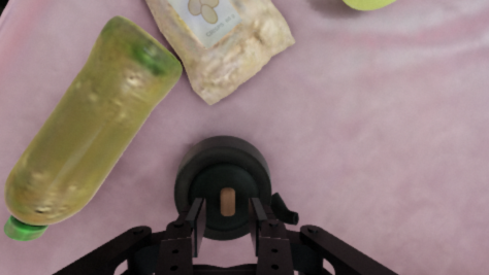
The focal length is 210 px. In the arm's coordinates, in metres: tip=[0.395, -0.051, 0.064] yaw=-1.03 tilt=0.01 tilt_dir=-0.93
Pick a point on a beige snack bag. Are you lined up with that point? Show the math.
Beige snack bag: pixel (200, 15)
Spot straight below the gripper: (227, 206)
Gap right in the image ≈ -0.024 m
Gap up in the image ≈ 0.156 m
Image right, in the arm's axes = (cos(yaw), sin(yaw)) = (cos(-1.03), sin(-1.03)) = (0.515, -0.857)
Image up, in the arm's axes = (-sin(yaw), cos(yaw)) = (0.857, 0.515)
Move = gap right × image right + gap up × image up = -0.024 × (0.515, -0.857) + 0.156 × (0.857, 0.515) = (0.121, 0.101) m
Target = tip + move = (0.395, -0.051) + (0.121, 0.101) = (0.516, 0.050) m
Distance to move = √(0.121² + 0.101²) = 0.158 m
Lined up (within 0.02 m)? 0.158 ≥ 0.02, so no
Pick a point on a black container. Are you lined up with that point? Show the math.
Black container: pixel (205, 150)
Spot straight below the gripper: (227, 206)
Gap right in the image ≈ -0.018 m
Gap up in the image ≈ 0.040 m
Image right, in the arm's axes = (cos(yaw), sin(yaw)) = (cos(-1.03), sin(-1.03)) = (0.515, -0.857)
Image up, in the arm's axes = (-sin(yaw), cos(yaw)) = (0.857, 0.515)
Move = gap right × image right + gap up × image up = -0.018 × (0.515, -0.857) + 0.040 × (0.857, 0.515) = (0.025, 0.036) m
Target = tip + move = (0.395, -0.051) + (0.025, 0.036) = (0.420, -0.015) m
Distance to move = √(0.025² + 0.036²) = 0.044 m
Lined up (within 0.02 m)? 0.044 ≥ 0.02, so no
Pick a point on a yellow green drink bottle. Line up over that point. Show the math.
Yellow green drink bottle: pixel (96, 129)
Spot straight below the gripper: (227, 206)
Gap right in the image ≈ -0.100 m
Gap up in the image ≈ 0.058 m
Image right, in the arm's axes = (cos(yaw), sin(yaw)) = (cos(-1.03), sin(-1.03)) = (0.515, -0.857)
Image up, in the arm's axes = (-sin(yaw), cos(yaw)) = (0.857, 0.515)
Move = gap right × image right + gap up × image up = -0.100 × (0.515, -0.857) + 0.058 × (0.857, 0.515) = (-0.002, 0.116) m
Target = tip + move = (0.395, -0.051) + (-0.002, 0.116) = (0.393, 0.065) m
Distance to move = √((-0.002)² + 0.116²) = 0.116 m
Lined up already (within 0.02 m)? 0.116 ≥ 0.02, so no
